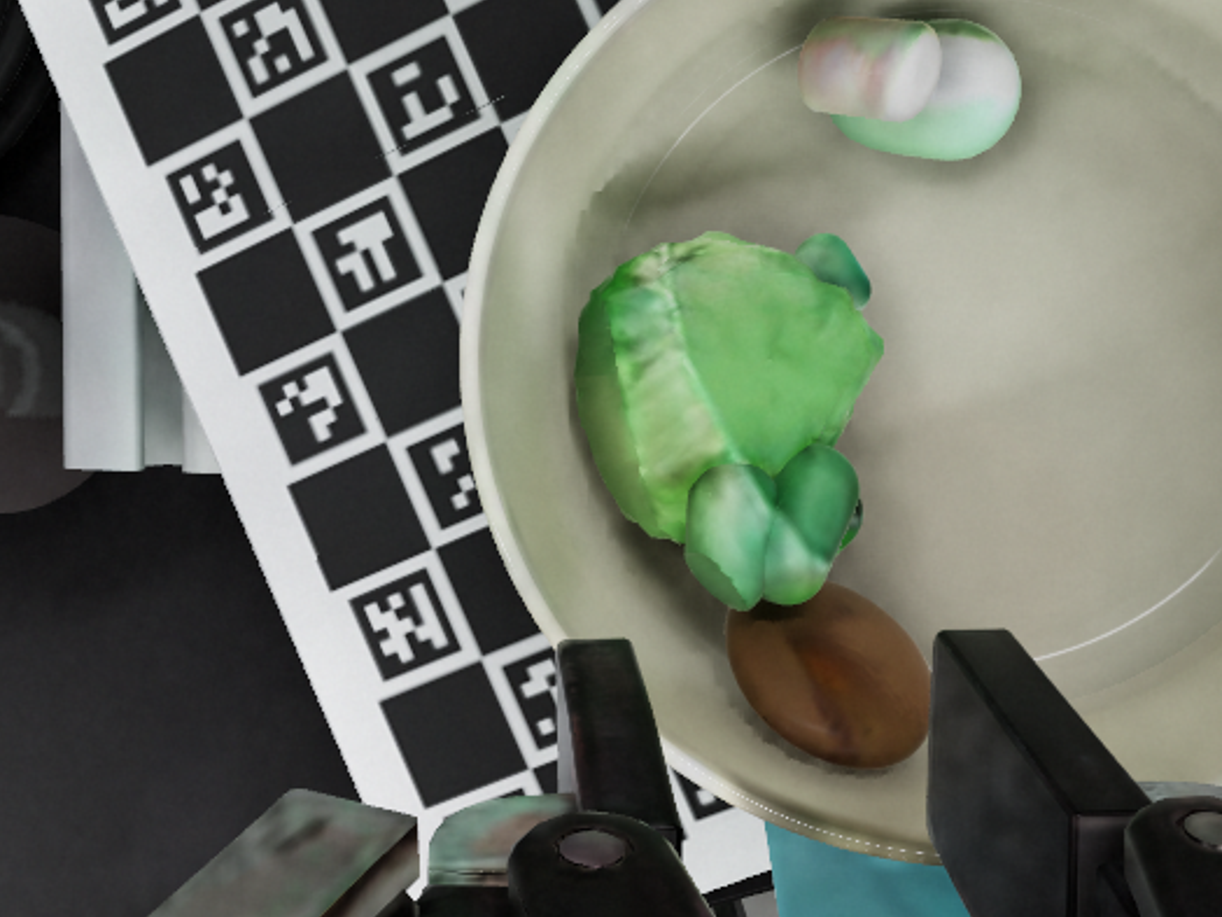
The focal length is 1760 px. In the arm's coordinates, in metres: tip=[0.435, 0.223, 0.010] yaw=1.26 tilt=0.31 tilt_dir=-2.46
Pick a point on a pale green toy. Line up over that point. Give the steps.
Pale green toy: at (906, 78)
Spot straight below the gripper: (823, 571)
Offset right in the image ≈ 0.011 m
Offset up in the image ≈ 0.070 m
Image right, in the arm's axes = (cos(yaw), sin(yaw)) = (cos(1.26), sin(1.26)) = (0.306, 0.952)
Image up, in the arm's axes = (-sin(yaw), cos(yaw)) = (-0.952, 0.306)
Move = offset right × image right + offset up × image up = 0.011 × (0.306, 0.952) + 0.070 × (-0.952, 0.306) = (-0.063, 0.032) m
Target = tip + move = (0.435, 0.223) + (-0.063, 0.032) = (0.372, 0.255) m
Distance to move = √((-0.063)² + 0.032²) = 0.071 m
Lined up before moving (within 0.02 m)? 0.071 ≥ 0.02, so no
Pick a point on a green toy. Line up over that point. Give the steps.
Green toy: at (679, 355)
Spot straight below the gripper: (823, 571)
Offset right in the image ≈ -0.020 m
Offset up in the image ≈ 0.032 m
Image right, in the arm's axes = (cos(yaw), sin(yaw)) = (cos(1.26), sin(1.26)) = (0.306, 0.952)
Image up, in the arm's axes = (-sin(yaw), cos(yaw)) = (-0.952, 0.306)
Move = offset right × image right + offset up × image up = -0.020 × (0.306, 0.952) + 0.032 × (-0.952, 0.306) = (-0.037, -0.009) m
Target = tip + move = (0.435, 0.223) + (-0.037, -0.009) = (0.398, 0.214) m
Distance to move = √((-0.037)² + (-0.009)²) = 0.038 m
Lined up before moving (within 0.02 m)? 0.038 ≥ 0.02, so no
